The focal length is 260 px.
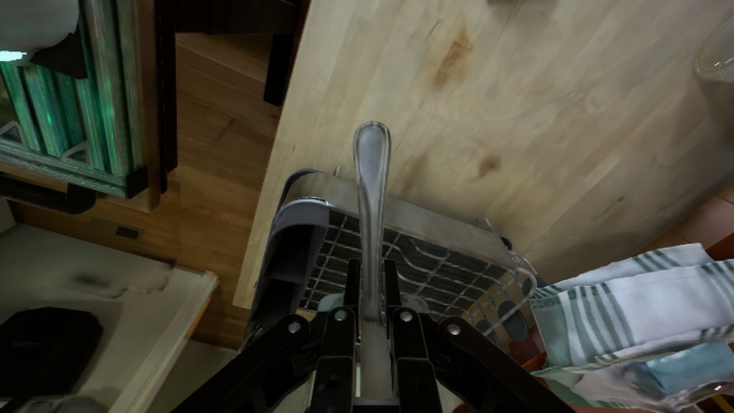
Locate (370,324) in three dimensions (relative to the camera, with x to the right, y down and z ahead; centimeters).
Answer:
(0.2, 6.7, 14.7)

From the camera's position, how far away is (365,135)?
6.60 inches

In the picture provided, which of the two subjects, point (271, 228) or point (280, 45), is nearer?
point (271, 228)

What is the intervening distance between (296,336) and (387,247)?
1.114 ft

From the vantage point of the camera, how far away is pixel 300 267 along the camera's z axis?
1.101ft

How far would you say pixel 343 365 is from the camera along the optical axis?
0.085 m

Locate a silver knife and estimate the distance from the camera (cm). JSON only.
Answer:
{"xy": [371, 134], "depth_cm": 16.7}

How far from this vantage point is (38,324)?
123.9cm

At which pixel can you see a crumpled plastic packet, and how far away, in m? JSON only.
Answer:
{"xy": [709, 370], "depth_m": 0.282}

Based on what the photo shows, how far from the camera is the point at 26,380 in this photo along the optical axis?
1.095m

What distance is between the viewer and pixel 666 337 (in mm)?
295

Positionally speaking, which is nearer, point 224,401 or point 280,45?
point 224,401

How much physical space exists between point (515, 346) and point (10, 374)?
1.933 meters

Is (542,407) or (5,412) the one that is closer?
(542,407)

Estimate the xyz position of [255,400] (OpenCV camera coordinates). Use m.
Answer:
(-0.038, 0.066, 0.089)

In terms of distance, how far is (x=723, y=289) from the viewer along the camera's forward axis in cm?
27.4

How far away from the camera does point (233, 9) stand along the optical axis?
0.509 meters

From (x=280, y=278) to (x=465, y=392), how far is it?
25.3cm

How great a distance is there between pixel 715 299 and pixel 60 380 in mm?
2008
